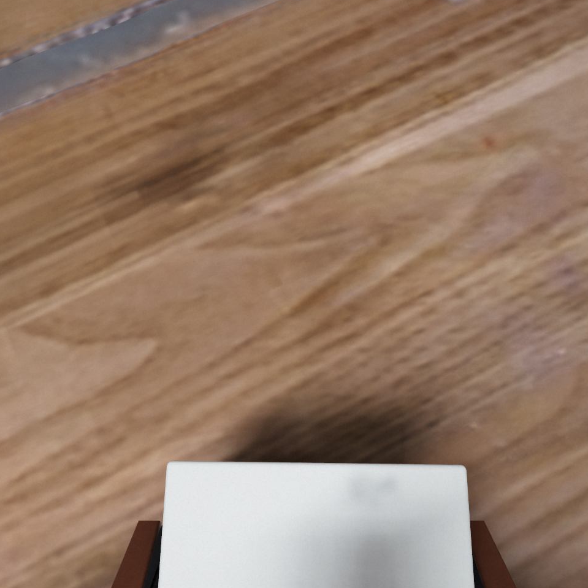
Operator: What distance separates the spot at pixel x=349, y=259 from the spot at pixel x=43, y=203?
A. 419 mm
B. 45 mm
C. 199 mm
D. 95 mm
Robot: D.
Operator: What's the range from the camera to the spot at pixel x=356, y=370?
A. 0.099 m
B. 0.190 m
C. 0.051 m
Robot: B.
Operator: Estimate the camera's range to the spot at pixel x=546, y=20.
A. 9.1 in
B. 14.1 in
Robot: A.
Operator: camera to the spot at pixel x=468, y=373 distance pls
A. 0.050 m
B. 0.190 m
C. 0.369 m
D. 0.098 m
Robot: B.
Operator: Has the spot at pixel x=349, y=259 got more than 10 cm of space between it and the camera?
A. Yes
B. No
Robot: A.
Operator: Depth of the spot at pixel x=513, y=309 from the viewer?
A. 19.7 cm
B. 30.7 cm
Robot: A.
